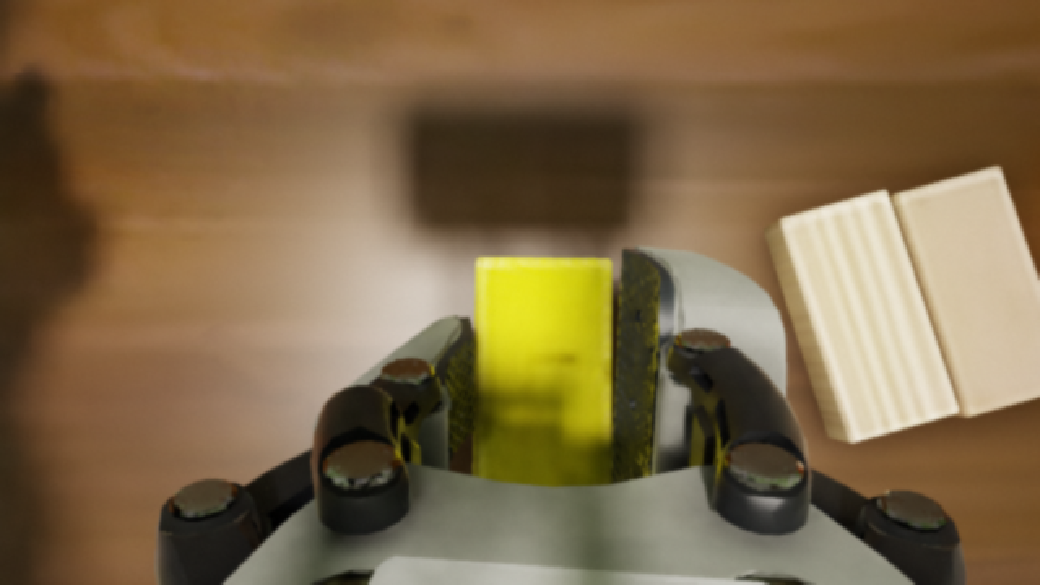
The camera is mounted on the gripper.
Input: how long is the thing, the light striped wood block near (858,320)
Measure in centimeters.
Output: 5.9 centimeters
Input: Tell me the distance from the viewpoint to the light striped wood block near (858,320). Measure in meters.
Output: 0.186 meters
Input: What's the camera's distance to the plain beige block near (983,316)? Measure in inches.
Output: 7.3 inches
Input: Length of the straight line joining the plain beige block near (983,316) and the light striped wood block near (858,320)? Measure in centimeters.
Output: 3.2 centimeters
